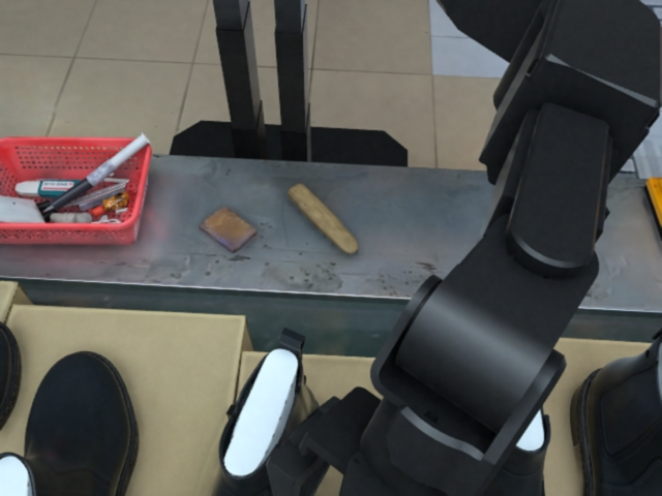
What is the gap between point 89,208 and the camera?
0.90 meters

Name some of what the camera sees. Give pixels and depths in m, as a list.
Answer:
- marker (88, 184): 0.865 m
- light wooden stick (348, 244): 0.859 m

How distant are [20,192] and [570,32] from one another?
0.76 m

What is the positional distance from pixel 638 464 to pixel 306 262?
46.6 cm

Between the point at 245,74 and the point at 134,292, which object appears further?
the point at 245,74

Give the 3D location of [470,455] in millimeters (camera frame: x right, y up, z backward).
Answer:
(64, -95, -295)

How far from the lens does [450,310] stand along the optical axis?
29.2 centimetres

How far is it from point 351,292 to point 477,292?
0.54 meters

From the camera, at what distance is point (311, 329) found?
82.2 cm

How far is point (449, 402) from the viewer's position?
0.32 m

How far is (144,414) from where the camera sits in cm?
62.9

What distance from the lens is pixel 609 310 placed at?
0.83m

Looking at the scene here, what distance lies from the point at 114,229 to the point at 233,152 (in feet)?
2.82

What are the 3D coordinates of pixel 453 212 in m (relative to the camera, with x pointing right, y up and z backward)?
(0.174, 0.051, -0.911)

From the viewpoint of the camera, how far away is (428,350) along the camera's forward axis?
0.29 meters

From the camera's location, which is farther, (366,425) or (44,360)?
(44,360)

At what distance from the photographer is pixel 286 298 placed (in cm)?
84.5

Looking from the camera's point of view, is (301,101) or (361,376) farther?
(301,101)
